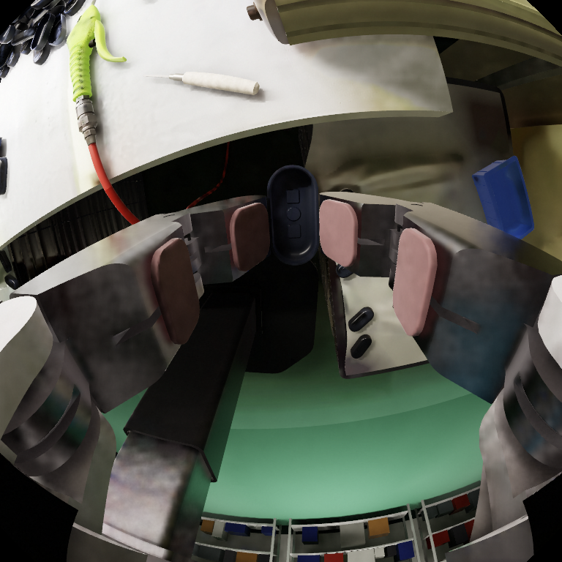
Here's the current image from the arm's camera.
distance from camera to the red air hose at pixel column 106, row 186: 19 cm
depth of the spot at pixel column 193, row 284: 8 cm
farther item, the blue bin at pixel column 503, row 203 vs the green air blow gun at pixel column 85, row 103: the blue bin
